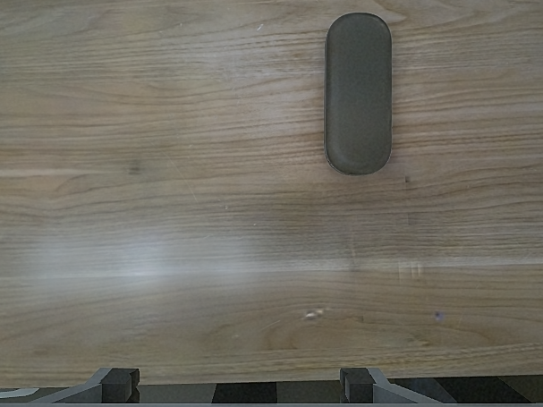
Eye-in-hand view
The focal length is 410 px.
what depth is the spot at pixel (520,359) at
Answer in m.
It's about 0.422m away.
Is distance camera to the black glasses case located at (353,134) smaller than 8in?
no
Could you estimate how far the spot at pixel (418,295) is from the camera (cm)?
Maybe 42.2cm.
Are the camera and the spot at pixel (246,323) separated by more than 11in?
yes
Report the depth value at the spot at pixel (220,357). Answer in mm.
Depth: 419mm.
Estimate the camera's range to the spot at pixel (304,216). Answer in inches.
It's 16.6in away.
